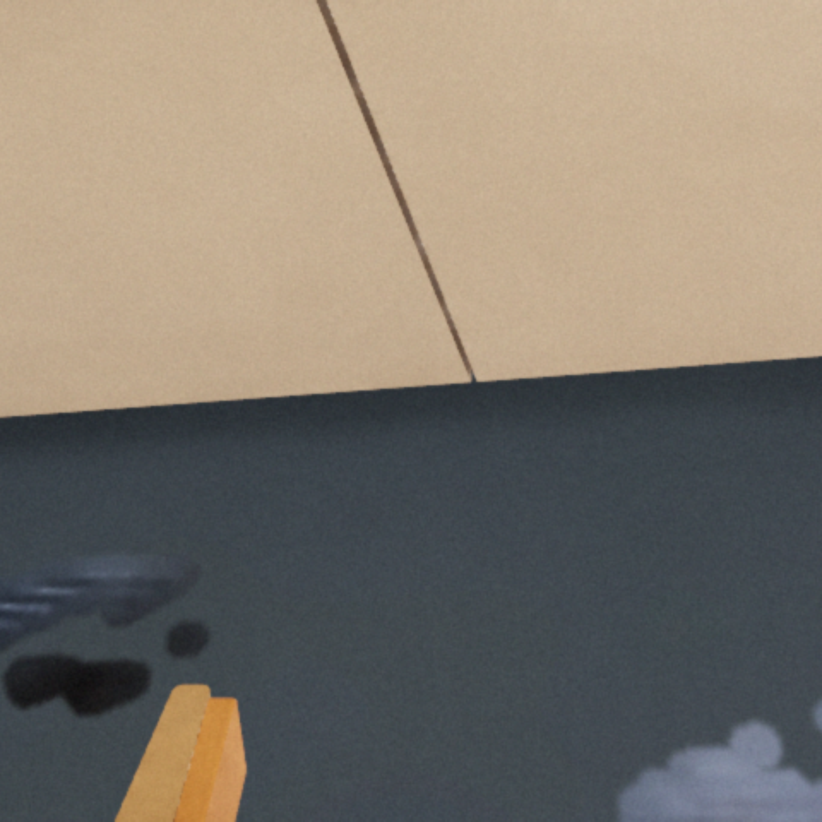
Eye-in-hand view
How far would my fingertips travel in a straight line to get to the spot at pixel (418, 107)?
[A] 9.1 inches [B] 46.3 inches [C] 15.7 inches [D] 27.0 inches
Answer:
[C] 15.7 inches
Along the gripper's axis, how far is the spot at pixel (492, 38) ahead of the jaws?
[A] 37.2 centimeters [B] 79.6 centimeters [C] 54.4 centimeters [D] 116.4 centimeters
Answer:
[A] 37.2 centimeters
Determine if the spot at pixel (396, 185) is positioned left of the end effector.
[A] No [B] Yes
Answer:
[B] Yes
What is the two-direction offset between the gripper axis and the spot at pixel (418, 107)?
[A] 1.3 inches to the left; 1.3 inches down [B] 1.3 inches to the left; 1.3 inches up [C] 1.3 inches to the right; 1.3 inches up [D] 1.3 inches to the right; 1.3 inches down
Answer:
[A] 1.3 inches to the left; 1.3 inches down
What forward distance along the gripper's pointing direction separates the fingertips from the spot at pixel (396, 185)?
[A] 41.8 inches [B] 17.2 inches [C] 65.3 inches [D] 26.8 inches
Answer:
[B] 17.2 inches
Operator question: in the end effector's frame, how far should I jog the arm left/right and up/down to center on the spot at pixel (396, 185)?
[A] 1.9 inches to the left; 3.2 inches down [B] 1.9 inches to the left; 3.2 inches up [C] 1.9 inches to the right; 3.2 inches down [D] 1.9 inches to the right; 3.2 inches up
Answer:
[A] 1.9 inches to the left; 3.2 inches down
